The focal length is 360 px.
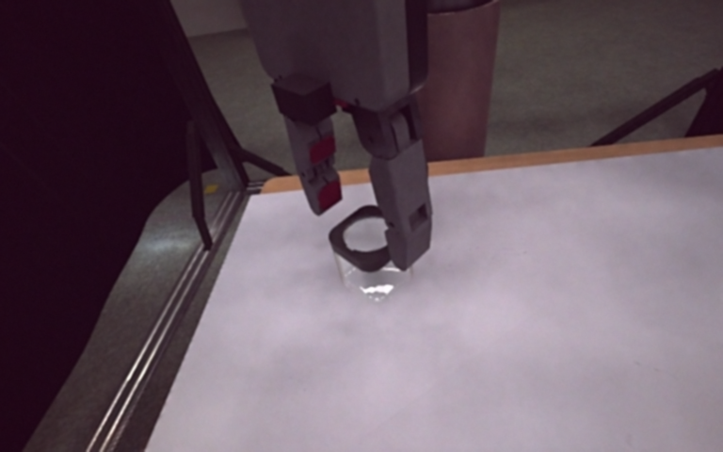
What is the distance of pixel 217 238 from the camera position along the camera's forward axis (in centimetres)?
148.8

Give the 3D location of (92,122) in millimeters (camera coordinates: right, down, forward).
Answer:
(-1106, -424, 1469)

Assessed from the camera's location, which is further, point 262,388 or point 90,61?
point 90,61

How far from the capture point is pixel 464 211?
500mm

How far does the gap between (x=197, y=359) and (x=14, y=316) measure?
1.06 metres

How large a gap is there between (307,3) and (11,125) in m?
1.49

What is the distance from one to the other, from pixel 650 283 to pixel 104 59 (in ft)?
6.27

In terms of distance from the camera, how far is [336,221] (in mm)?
523

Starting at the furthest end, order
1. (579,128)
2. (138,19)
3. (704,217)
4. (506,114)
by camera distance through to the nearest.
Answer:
(506,114), (579,128), (138,19), (704,217)

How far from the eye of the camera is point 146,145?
169.0cm

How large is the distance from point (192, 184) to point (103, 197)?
1.349ft

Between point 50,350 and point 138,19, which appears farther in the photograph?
point 138,19

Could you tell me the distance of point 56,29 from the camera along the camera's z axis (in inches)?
52.26

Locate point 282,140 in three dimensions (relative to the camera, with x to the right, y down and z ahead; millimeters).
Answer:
(-453, -491, 2056)

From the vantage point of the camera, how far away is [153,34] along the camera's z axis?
1.24 m

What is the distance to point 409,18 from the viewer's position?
196 millimetres

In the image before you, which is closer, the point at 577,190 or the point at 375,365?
the point at 375,365

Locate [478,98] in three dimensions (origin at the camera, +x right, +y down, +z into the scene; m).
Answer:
(0.195, -0.212, 0.593)

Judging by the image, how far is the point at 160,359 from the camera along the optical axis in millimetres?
1130

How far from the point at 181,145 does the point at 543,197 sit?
5.858 ft

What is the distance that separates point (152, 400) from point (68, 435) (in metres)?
0.23

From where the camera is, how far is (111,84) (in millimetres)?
1516

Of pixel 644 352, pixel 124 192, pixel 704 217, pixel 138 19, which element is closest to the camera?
pixel 644 352
